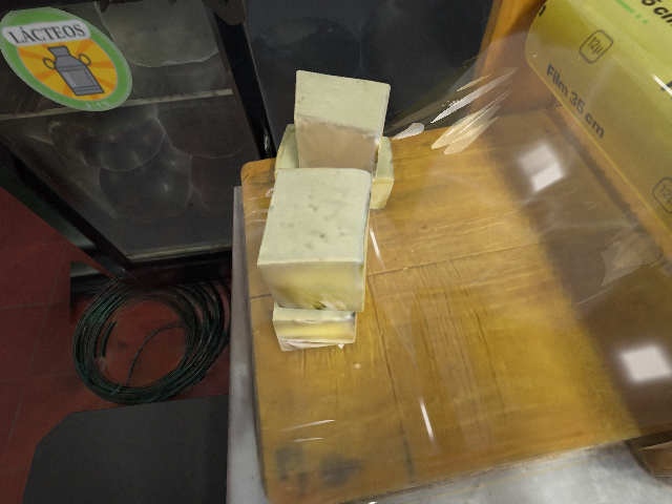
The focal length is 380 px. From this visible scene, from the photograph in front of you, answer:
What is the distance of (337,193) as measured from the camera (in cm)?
25.8

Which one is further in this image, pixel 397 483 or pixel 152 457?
pixel 152 457

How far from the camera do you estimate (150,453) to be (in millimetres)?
860

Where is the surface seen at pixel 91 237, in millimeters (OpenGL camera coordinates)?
(-652, 38, -1005)

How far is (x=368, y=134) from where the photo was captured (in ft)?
1.048

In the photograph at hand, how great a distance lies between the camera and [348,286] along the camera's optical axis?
0.798 feet

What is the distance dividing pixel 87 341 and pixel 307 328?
1271mm

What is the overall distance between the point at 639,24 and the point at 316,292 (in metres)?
0.310

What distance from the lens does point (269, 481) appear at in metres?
0.286

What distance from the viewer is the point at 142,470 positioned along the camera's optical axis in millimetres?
843

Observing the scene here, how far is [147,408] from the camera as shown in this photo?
2.980 ft

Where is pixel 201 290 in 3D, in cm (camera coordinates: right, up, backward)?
(-47.0, -13.3, -130.9)

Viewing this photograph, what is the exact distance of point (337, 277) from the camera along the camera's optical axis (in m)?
0.236

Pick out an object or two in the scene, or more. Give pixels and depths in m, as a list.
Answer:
- pale yellow cheese block (342, 127): 0.321 m

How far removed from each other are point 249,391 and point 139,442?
0.716 metres

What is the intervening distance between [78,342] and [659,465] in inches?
57.04

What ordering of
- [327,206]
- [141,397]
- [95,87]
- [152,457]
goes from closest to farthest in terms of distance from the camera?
[327,206], [95,87], [152,457], [141,397]

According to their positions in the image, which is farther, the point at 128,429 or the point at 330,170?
the point at 128,429
